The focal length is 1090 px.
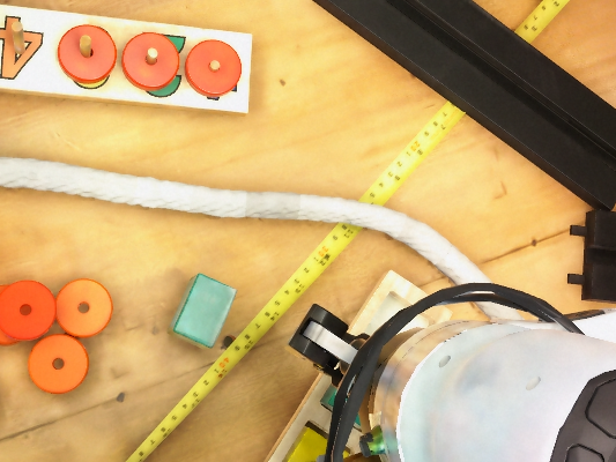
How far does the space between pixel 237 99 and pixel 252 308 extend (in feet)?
0.45

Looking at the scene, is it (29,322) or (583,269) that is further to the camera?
(583,269)

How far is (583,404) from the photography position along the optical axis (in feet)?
1.11

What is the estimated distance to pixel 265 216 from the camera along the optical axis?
0.71 metres

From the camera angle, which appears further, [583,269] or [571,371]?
[583,269]

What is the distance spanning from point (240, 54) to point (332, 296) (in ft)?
0.56

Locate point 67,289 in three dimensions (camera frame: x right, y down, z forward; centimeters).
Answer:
(-15.0, 3.6, 68.0)

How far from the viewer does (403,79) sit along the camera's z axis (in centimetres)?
75.7

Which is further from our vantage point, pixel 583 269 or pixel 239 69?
pixel 583 269

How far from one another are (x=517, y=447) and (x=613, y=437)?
1.21 inches

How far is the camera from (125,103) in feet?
2.31

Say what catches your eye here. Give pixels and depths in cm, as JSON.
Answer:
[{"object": "tape measure", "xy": [339, 244], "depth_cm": 73.1}, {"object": "white rope", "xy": [28, 178], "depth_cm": 67.8}, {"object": "short black rail", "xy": [614, 272], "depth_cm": 76.2}, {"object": "red ring", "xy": [102, 49], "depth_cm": 68.8}, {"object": "long black rail", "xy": [574, 128], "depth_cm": 77.6}, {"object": "teal block", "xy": [215, 297], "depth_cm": 67.2}]

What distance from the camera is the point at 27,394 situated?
26.67 inches

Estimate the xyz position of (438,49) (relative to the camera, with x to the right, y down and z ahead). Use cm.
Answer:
(9.0, -12.5, 74.8)

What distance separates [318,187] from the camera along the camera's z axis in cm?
73.4

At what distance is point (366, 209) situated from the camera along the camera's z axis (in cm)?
72.1

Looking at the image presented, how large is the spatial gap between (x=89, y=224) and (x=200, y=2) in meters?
0.17

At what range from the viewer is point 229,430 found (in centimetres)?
70.3
